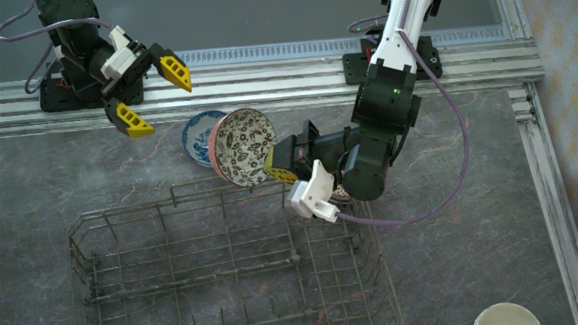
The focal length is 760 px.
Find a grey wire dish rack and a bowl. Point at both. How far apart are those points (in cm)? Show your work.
Grey wire dish rack: pixel (94, 293), depth ≈ 130.6 cm
Bowl: pixel (234, 144), depth ≈ 116.0 cm
Difference in the image plane ≈ 35.5 cm
Depth difference = 130.6 − 116.0 = 14.6 cm
Total distance = √(difference in the image plane² + depth difference²) = √(35.5² + 14.6²) = 38.4 cm
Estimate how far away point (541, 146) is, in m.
1.553
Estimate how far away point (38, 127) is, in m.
1.501
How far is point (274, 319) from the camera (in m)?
1.282
